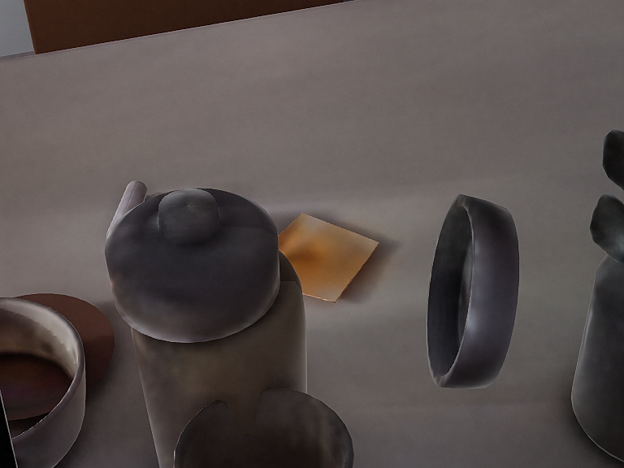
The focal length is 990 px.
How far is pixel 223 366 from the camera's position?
0.38m

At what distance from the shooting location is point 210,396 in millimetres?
393

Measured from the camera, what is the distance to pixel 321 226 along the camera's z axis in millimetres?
627

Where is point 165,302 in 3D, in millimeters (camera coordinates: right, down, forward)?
(-54, 25, 364)

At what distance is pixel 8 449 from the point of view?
0.802 ft

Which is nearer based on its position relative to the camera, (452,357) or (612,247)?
(452,357)

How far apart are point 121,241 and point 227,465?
10.7 centimetres

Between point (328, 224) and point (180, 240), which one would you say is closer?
point (180, 240)

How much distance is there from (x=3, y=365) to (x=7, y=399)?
0.03 m

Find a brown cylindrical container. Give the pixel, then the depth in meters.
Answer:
(209, 344), 0.380 meters

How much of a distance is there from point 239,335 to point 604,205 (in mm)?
182

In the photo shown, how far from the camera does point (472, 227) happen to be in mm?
346

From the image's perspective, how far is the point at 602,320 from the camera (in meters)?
0.45

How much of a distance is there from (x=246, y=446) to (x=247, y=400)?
28 millimetres

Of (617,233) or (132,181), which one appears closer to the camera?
(617,233)

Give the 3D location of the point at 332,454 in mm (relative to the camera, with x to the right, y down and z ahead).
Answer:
(8, 89, 398)

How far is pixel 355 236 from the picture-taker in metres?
0.62

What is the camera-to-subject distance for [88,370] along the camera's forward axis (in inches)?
20.52
